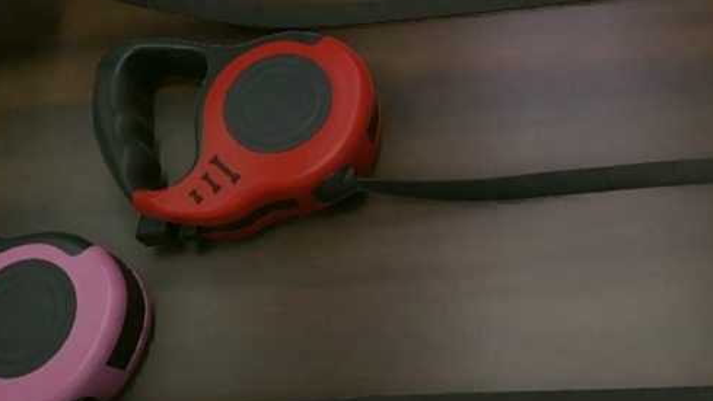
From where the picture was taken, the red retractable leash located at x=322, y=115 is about 295 millimeters away.
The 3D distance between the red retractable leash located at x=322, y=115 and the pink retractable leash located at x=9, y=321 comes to 141 millimeters.
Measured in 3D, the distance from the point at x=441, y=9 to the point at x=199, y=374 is 190 millimeters.
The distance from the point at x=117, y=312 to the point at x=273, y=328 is 59 millimeters.
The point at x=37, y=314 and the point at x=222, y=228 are 74 millimeters apart.
